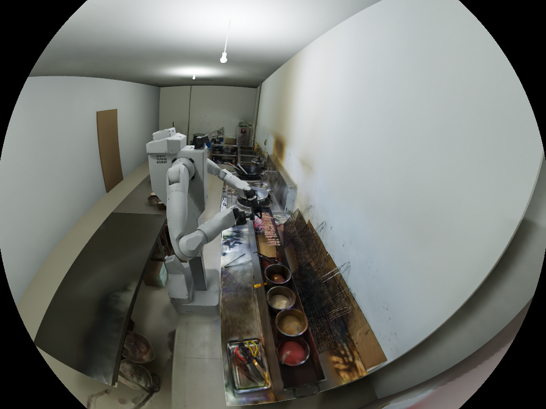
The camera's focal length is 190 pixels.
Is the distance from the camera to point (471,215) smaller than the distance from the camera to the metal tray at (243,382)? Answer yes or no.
Yes
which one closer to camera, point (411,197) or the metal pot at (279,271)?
Point (411,197)
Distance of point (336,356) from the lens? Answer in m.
0.827 meters
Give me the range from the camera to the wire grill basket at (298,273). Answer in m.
1.338 meters
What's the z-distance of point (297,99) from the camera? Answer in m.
2.086 meters
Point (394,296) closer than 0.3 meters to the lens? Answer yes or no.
No
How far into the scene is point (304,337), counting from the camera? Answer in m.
0.816 meters
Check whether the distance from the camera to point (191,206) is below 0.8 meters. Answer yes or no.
No
